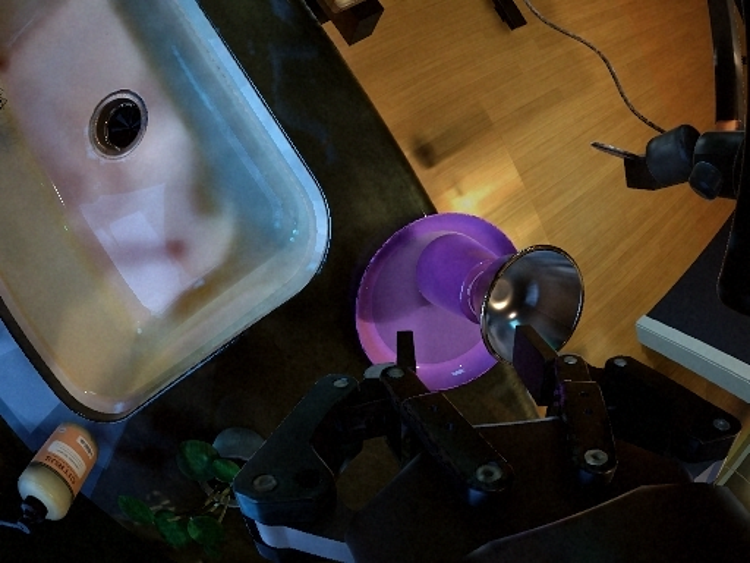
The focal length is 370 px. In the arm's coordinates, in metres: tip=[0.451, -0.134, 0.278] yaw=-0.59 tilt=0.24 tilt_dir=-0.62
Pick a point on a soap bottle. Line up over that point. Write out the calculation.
Soap bottle: at (63, 478)
Spot straight below the gripper: (375, 262)
Offset right in the image ≈ -0.369 m
Offset up in the image ≈ -0.177 m
Image right, in the arm's axes = (cos(yaw), sin(yaw)) = (cos(-0.59), sin(-0.59)) = (0.831, -0.556)
Image up, in the arm's axes = (-sin(yaw), cos(yaw)) = (0.556, 0.831)
Move = offset right · image right + offset up · image up = -0.369 · (0.831, -0.556) + (-0.177) · (0.556, 0.831) = (-0.405, 0.058) m
Goal = tip + move = (0.451, -0.134) + (-0.405, 0.058) = (0.046, -0.076) m
Length of the move = √((-0.405)² + 0.058²) = 0.409 m
Lined up before moving (within 0.02 m)? 0.409 ≥ 0.02, so no
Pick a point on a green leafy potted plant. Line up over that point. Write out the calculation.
Green leafy potted plant: at (201, 468)
Spot straight below the gripper: (375, 262)
Offset right in the image ≈ -0.191 m
Offset up in the image ≈ -0.158 m
Image right, in the arm's axes = (cos(yaw), sin(yaw)) = (cos(-0.59), sin(-0.59)) = (0.831, -0.556)
Image up, in the arm's axes = (-sin(yaw), cos(yaw)) = (0.556, 0.831)
Move = offset right · image right + offset up · image up = -0.191 · (0.831, -0.556) + (-0.158) · (0.556, 0.831) = (-0.247, -0.025) m
Goal = tip + move = (0.451, -0.134) + (-0.247, -0.025) = (0.204, -0.159) m
Length of the move = √((-0.247)² + (-0.025)²) = 0.248 m
Lined up before moving (within 0.02 m)? 0.248 ≥ 0.02, so no
